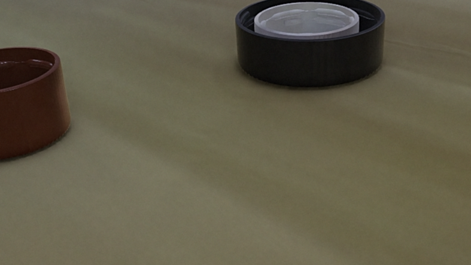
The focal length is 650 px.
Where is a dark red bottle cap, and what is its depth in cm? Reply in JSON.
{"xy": [6, 114], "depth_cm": 14.3}
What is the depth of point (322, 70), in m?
0.173
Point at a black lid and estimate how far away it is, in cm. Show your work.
Position in the image: (359, 63)
Endpoints: (236, 40), (384, 40)
Size in the image = 384 - 236 = 148 px
Physical size ≈ 4.1 cm
Distance = focal length * physical size / size in the image = 650 * 4.1 / 148 = 18.0 cm
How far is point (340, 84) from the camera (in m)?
0.176
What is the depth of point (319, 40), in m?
0.169
